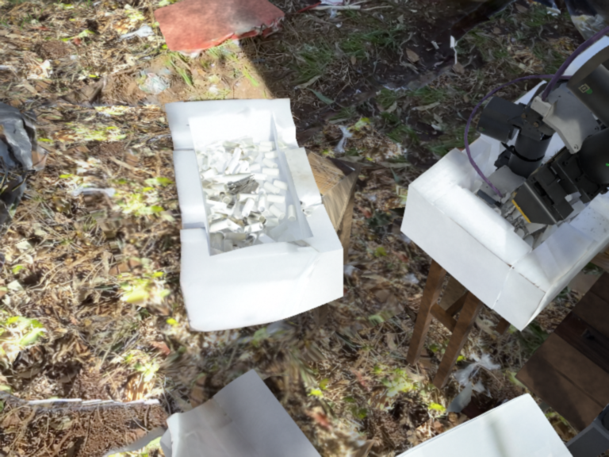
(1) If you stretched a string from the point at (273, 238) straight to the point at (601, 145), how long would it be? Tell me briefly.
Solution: Straight line: 0.939 metres.
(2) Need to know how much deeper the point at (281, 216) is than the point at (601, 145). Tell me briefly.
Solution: by 0.895 metres
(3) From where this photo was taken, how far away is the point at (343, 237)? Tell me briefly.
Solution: Somewhere near 1.977 metres.
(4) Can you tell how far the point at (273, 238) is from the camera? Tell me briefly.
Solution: About 1.457 metres.
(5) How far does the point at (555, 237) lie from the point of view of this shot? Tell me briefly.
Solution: It's roughly 0.999 metres from the lens.
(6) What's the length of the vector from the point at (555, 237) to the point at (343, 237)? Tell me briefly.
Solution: It comes to 1.023 metres.
